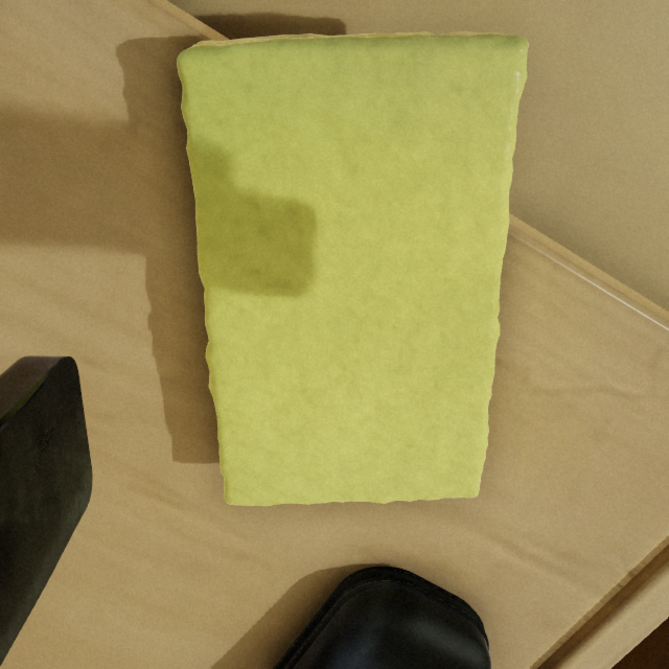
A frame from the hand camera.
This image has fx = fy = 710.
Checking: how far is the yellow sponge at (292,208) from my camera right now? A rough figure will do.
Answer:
approximately 0.15 m
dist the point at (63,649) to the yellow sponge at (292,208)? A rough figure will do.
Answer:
approximately 0.19 m
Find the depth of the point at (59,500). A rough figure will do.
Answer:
approximately 0.09 m
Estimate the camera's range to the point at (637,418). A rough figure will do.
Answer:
approximately 0.21 m
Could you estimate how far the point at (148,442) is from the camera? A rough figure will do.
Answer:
approximately 0.21 m
